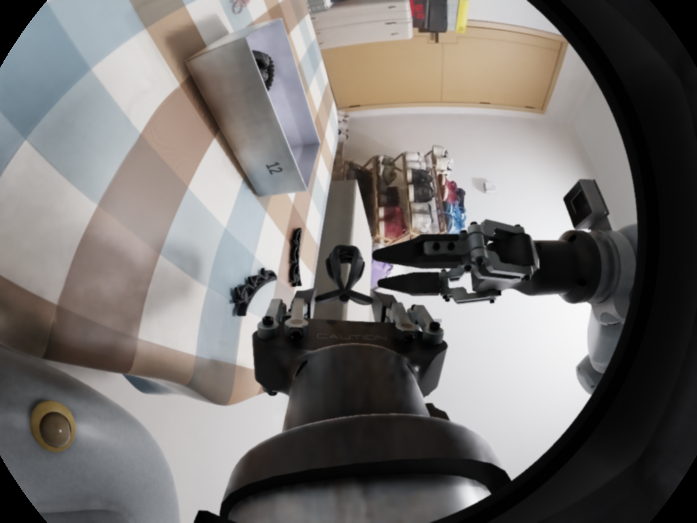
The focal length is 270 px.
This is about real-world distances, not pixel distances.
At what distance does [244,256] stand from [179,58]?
21.8cm

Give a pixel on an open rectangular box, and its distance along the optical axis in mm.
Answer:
(279, 147), 253 mm

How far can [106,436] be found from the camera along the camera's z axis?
0.200 m

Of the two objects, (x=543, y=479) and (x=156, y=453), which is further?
(x=156, y=453)

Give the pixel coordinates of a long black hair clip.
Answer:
(297, 235)

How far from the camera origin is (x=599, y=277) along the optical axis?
16.3 centimetres

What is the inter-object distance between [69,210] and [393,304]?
7.94 inches

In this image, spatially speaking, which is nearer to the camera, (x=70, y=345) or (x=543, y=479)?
(x=543, y=479)

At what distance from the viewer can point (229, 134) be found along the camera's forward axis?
0.786 feet

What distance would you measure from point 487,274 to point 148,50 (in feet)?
0.995

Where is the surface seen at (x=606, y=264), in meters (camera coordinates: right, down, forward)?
(0.225, 0.003, 0.165)

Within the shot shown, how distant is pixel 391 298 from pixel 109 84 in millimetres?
253

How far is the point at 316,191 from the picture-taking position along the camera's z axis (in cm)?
54.6

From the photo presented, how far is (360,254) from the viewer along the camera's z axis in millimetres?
214

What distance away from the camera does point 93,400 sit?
22.0 centimetres

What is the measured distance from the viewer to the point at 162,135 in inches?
6.46

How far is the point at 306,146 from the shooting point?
14.05 inches

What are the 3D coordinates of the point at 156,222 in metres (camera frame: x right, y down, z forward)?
(-0.142, -0.029, 0.169)

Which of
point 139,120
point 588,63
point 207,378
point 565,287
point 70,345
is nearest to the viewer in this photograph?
point 588,63
